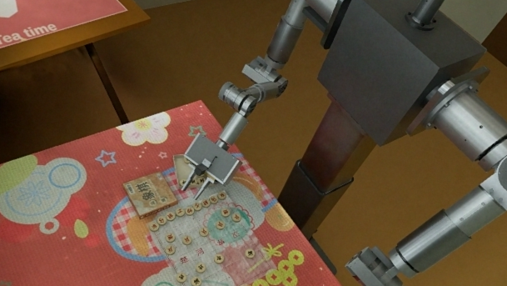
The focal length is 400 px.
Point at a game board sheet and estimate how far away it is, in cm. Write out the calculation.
Location: (236, 245)
Edge pixels: (170, 269), (248, 225)
Apparent size = sqrt((248 - 170)^2 + (269 - 225)^2) = 90 px
Actual size ≈ 26.9 cm
Depth = focal length * actual size / apparent size = 400 * 26.9 / 90 = 119.6 cm
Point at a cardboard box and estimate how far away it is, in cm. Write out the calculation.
Location: (160, 197)
Edge pixels: (130, 201), (168, 185)
Apparent size = sqrt((168 - 130)^2 + (201 - 185)^2) = 41 px
Actual size ≈ 12.4 cm
Depth = focal length * actual size / apparent size = 400 * 12.4 / 41 = 121.0 cm
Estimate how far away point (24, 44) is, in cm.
144.3
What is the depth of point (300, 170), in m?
1.356
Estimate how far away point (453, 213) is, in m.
0.817
